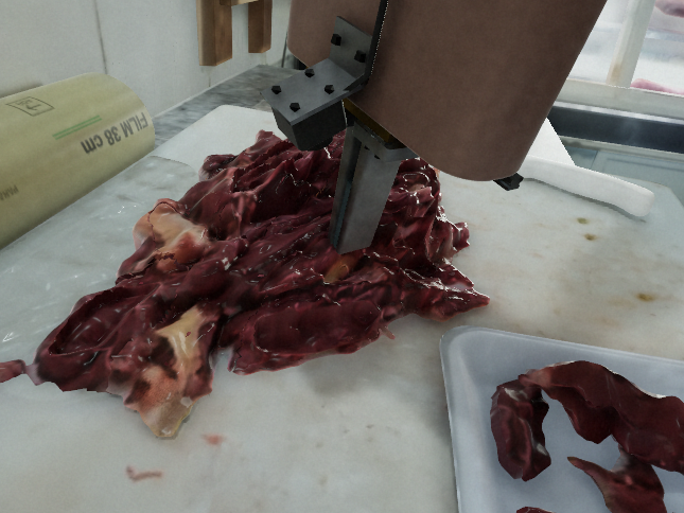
Q1. how far apart the spot at pixel (128, 298) and the spot at pixel (209, 449)
(A) 0.04 m (B) 0.10 m (C) 0.02 m (D) 0.06 m
A1. B

Q2. Do you think the spot at pixel (55, 109) or the beef strip located at (323, 266) is closer to the camera?
(A) the spot at pixel (55, 109) (B) the beef strip located at (323, 266)
A2. B

Q3. Find the depth of the spot at pixel (128, 298).
(A) 0.27 m (B) 0.55 m (C) 0.13 m
A3. A

